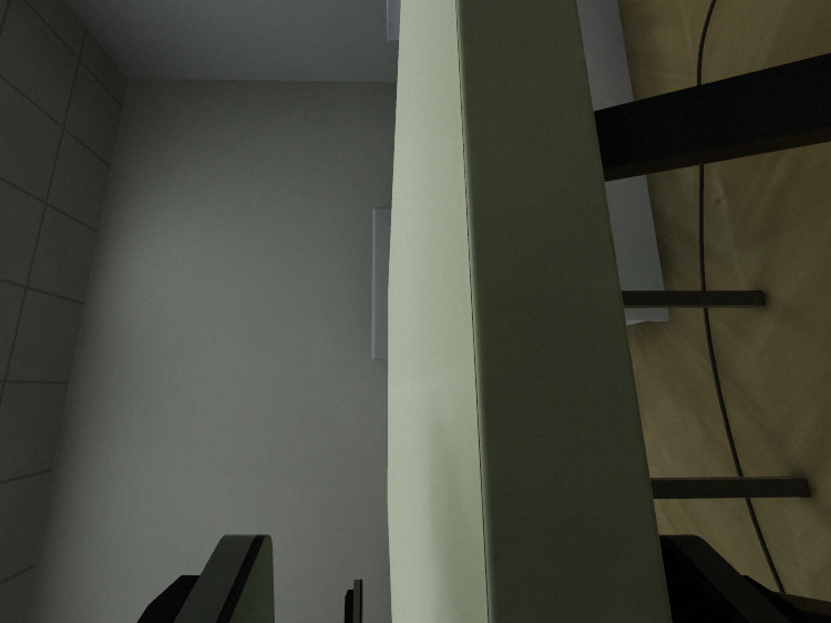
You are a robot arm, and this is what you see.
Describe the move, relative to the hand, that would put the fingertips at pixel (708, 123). Right 0.100 meters, up 0.095 meters, forward 0.088 meters
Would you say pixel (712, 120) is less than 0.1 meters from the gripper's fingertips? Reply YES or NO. NO
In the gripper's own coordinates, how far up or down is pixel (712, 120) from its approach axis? Up 0.096 meters
